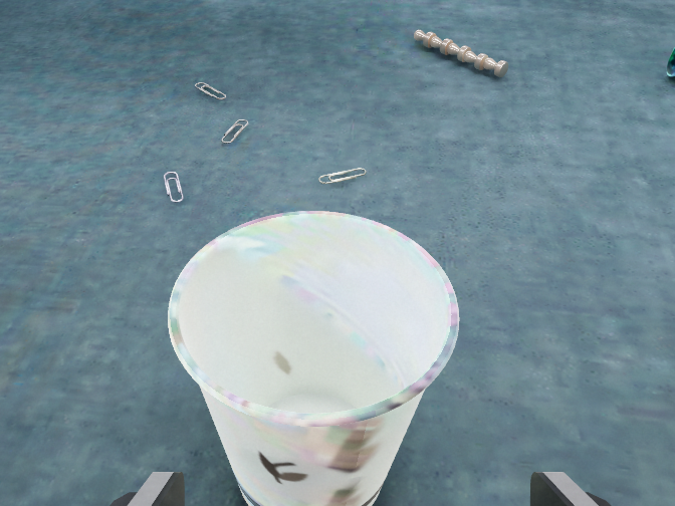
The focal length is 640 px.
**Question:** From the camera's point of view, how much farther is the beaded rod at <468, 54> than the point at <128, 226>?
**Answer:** The front-to-back separation from the point at <128, 226> back to the beaded rod at <468, 54> is 146 mm.

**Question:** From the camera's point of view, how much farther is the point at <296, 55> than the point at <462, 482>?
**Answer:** The front-to-back separation from the point at <462, 482> back to the point at <296, 55> is 256 mm.

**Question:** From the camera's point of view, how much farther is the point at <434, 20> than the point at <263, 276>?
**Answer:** The front-to-back separation from the point at <263, 276> back to the point at <434, 20> is 337 mm.

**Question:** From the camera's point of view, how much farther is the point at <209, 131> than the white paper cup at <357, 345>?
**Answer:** The front-to-back separation from the white paper cup at <357, 345> back to the point at <209, 131> is 174 mm.

